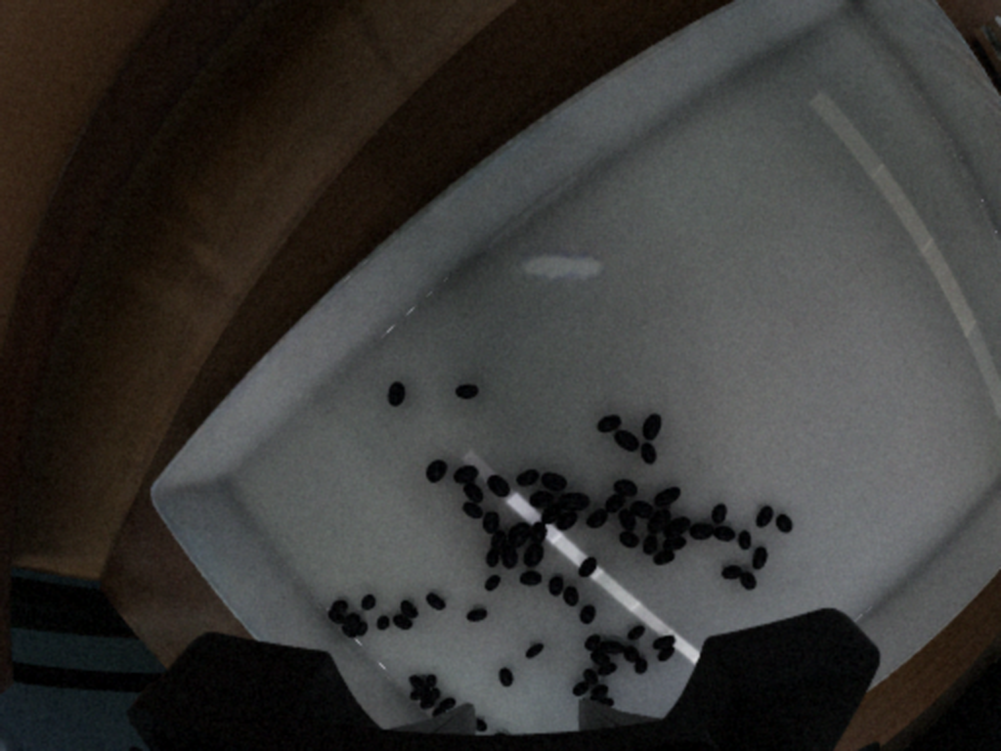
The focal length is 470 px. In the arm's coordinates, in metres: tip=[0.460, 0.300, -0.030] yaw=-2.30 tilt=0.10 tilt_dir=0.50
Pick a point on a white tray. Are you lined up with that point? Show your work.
White tray: pixel (829, 360)
Where the gripper would land: (535, 633)
Error right in the image ≈ 0.113 m
Error up in the image ≈ 0.108 m
Image right, in the arm's axes = (cos(yaw), sin(yaw)) = (cos(-2.30), sin(-2.30)) = (-0.666, -0.746)
Image up, in the arm's axes = (-sin(yaw), cos(yaw)) = (0.746, -0.666)
Move = error right × image right + error up × image up = 0.113 × (-0.666, -0.746) + 0.108 × (0.746, -0.666) = (0.005, -0.156) m
Target = tip + move = (0.460, 0.300) + (0.005, -0.156) = (0.465, 0.144) m
Length of the move = √(0.005² + (-0.156)²) = 0.156 m
Lined up (within 0.02 m)? 0.156 ≥ 0.02, so no
